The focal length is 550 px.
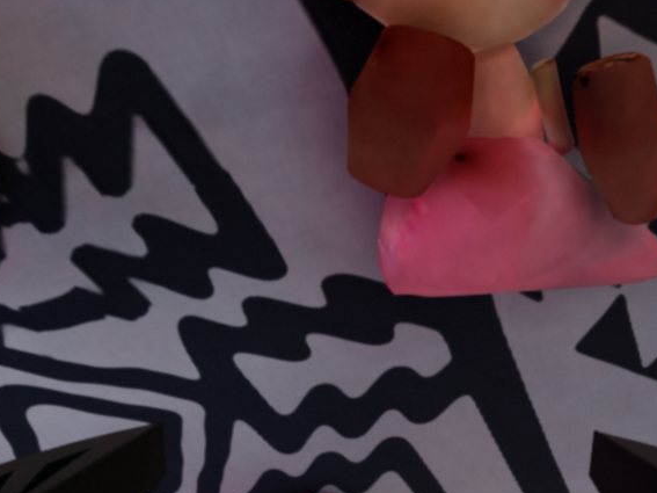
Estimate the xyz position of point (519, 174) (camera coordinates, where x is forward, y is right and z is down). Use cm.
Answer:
(11.0, 3.9, -1.5)

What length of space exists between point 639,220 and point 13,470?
0.410ft

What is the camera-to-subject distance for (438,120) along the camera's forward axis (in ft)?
0.33

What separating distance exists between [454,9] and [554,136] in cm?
3.6

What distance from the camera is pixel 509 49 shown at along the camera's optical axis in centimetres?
11.1

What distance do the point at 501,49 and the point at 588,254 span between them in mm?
53

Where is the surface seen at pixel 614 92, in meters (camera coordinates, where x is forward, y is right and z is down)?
(0.100, 0.053, -0.029)

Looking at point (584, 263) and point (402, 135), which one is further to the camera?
point (584, 263)

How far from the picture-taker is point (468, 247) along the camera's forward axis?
0.11m

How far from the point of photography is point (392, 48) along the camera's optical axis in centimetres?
10.0

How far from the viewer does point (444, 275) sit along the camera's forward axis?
11.3cm

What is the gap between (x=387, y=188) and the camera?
10.7cm

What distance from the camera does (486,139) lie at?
0.12m

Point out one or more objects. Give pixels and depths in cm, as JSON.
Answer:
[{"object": "doll", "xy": [435, 52], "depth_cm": 9.8}]

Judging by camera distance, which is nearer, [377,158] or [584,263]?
[377,158]

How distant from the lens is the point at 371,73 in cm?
10.1
